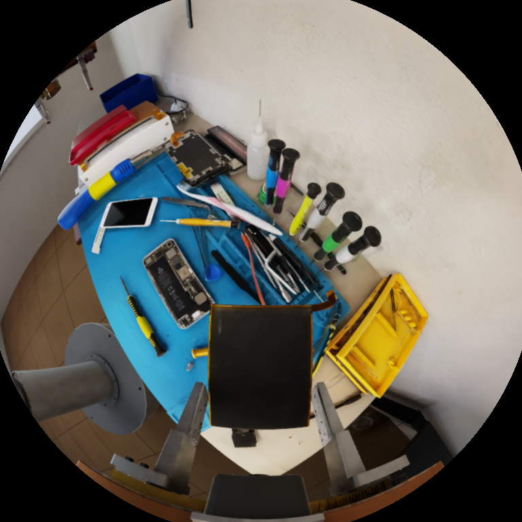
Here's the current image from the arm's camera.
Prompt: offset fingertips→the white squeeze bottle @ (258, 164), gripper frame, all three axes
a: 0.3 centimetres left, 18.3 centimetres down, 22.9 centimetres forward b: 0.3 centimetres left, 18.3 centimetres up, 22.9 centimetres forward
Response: b

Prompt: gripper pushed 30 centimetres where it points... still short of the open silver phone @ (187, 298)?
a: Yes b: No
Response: b

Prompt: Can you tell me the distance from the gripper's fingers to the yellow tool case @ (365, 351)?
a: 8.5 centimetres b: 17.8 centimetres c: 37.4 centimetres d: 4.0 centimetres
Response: b

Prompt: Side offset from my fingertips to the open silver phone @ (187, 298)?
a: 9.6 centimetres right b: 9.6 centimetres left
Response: b

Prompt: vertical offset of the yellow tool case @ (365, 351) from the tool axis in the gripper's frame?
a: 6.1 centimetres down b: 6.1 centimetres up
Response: a

